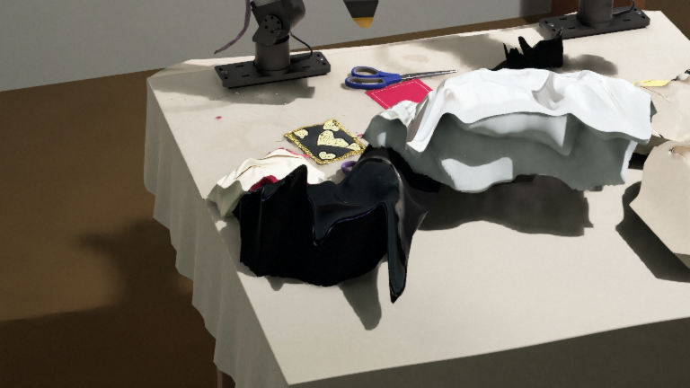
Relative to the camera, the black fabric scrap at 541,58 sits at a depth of 365 centimetres.
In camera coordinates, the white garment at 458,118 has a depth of 314 centimetres.
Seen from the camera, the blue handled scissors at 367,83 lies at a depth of 361 centimetres.
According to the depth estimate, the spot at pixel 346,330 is 295 centimetres from the camera.
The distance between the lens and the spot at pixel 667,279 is 306 centimetres.
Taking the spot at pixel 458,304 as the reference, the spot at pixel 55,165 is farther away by 185 centimetres.
